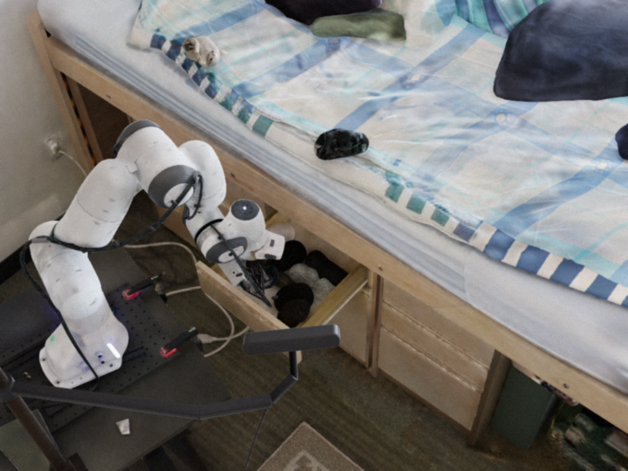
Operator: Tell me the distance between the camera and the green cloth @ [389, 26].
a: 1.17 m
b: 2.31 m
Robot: b
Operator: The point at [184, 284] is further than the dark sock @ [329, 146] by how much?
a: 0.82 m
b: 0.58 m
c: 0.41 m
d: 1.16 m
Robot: d
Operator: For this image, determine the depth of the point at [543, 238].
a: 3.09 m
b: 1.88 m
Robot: b
